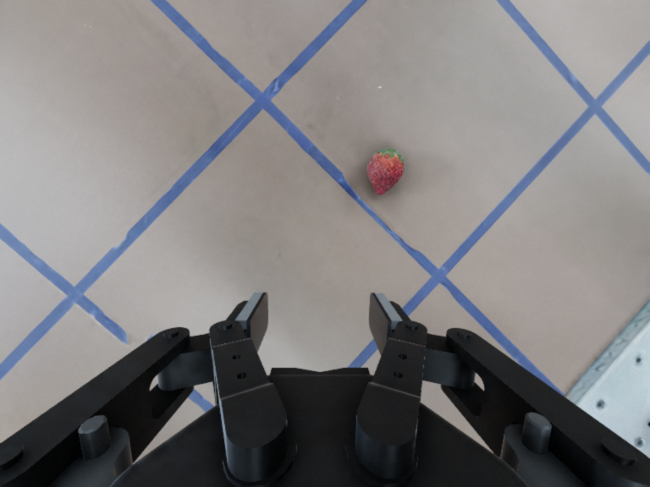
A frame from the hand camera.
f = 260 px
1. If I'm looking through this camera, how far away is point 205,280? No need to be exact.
24cm, roughly.
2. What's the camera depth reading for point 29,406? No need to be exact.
Its depth is about 24cm.
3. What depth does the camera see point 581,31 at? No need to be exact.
26cm from the camera.
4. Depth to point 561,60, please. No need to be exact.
Approximately 26cm.
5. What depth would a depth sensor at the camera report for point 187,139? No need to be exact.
Around 24cm.
